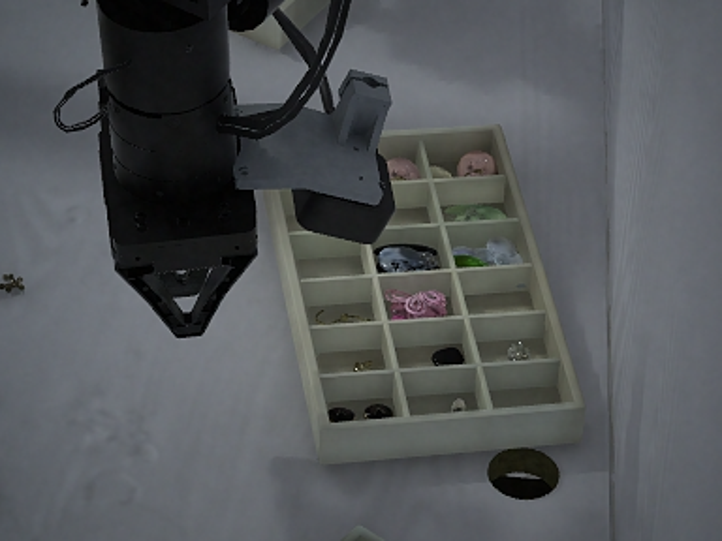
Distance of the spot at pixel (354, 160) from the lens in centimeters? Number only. 133
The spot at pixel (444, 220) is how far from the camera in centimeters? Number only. 156
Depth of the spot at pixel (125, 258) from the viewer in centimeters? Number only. 129
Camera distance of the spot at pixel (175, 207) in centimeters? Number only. 130
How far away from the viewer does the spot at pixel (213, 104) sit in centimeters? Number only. 127
